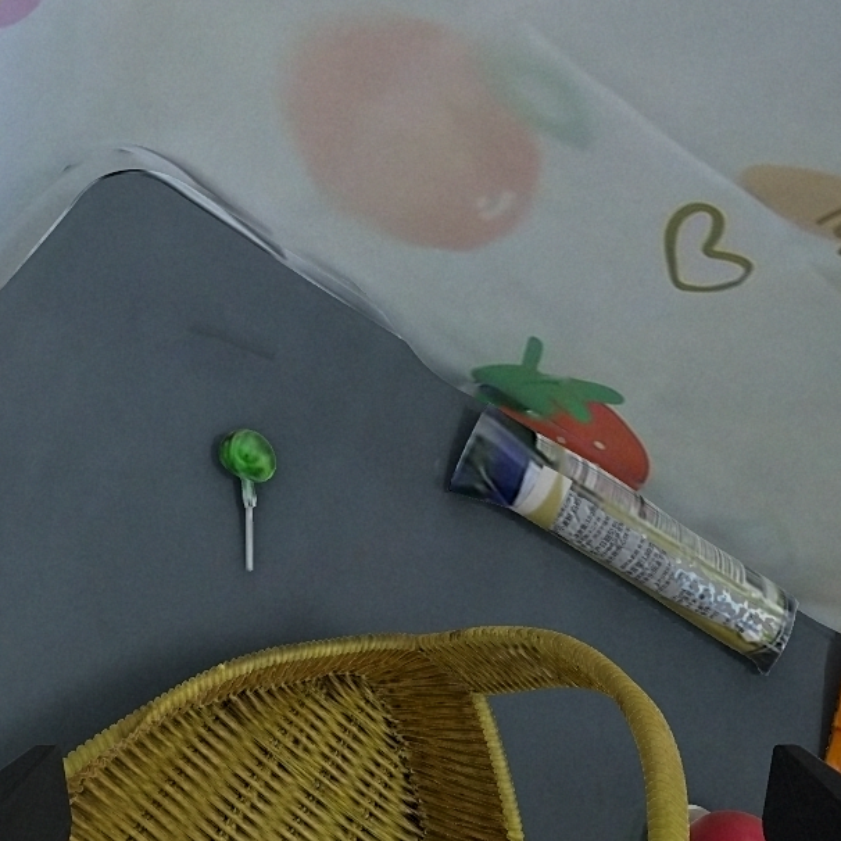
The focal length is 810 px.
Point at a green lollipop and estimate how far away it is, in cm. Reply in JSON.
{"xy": [253, 451], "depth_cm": 47.7}
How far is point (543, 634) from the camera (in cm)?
33.6
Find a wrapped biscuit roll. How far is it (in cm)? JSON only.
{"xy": [618, 541], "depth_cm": 55.3}
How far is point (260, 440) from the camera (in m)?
0.483
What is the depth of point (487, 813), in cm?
42.6
